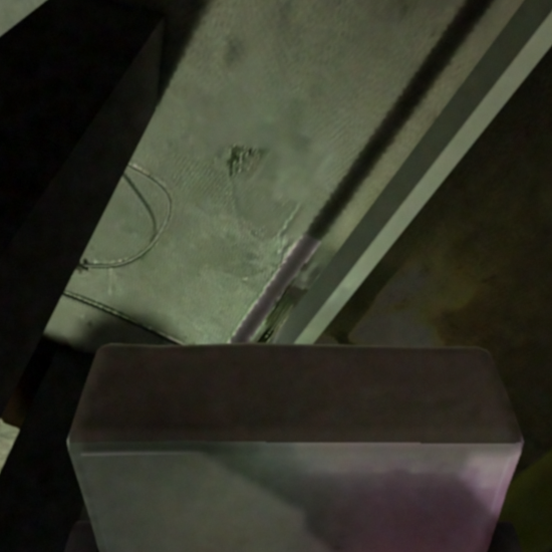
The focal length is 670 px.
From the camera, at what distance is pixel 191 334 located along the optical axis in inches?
49.82

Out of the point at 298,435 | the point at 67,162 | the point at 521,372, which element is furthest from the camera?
the point at 521,372

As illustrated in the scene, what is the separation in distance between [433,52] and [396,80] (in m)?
0.062

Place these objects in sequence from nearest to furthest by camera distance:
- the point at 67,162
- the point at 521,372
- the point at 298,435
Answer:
1. the point at 298,435
2. the point at 67,162
3. the point at 521,372

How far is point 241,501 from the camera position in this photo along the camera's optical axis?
8.5 centimetres

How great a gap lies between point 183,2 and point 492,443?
939 mm

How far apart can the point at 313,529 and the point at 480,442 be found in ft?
0.085

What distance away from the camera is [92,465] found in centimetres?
8.1

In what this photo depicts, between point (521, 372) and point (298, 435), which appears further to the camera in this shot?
point (521, 372)

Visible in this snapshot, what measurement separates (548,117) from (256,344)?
100.9 cm

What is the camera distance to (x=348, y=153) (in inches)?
40.68

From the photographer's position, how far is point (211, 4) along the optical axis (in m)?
0.919

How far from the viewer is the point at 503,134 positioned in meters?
1.002

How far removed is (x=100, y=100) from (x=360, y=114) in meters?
0.451

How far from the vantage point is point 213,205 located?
1100 millimetres

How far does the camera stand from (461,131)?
64.0 cm

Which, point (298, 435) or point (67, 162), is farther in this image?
point (67, 162)

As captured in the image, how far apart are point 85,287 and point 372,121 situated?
58.7 centimetres

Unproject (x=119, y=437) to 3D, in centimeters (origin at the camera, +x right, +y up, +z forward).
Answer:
(-1.9, -1.9, 8.0)

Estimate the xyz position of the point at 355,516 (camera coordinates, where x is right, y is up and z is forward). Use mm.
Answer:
(11, -32, 86)

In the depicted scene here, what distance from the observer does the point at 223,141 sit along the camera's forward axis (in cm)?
103.3

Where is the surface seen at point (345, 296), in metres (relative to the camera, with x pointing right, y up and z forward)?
(0.081, -0.024, 0.762)
